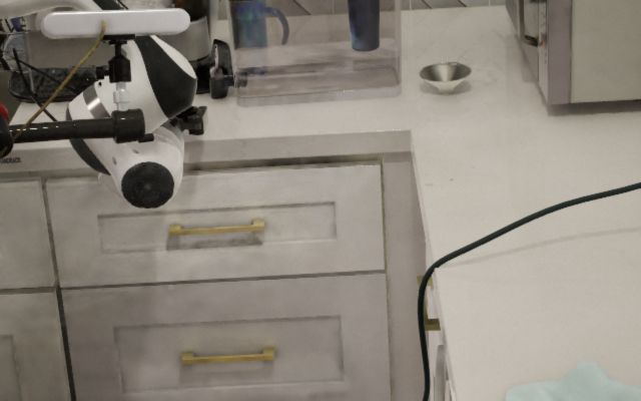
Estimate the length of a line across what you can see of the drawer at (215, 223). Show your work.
True size ~ 51.7 cm
Edges: (53, 233), (382, 214)
Apparent size = sqrt((382 - 53)**2 + (233 - 214)**2) = 330 px
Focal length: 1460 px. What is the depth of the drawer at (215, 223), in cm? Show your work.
Depth = focal length * true size / apparent size = 1460 * 51.7 / 330 = 228.7 cm
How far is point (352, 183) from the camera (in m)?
2.268
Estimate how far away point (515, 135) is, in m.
2.172
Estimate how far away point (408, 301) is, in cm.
235.5
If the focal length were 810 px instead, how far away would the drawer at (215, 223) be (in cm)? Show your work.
Depth = focal length * true size / apparent size = 810 * 51.7 / 330 = 126.9 cm
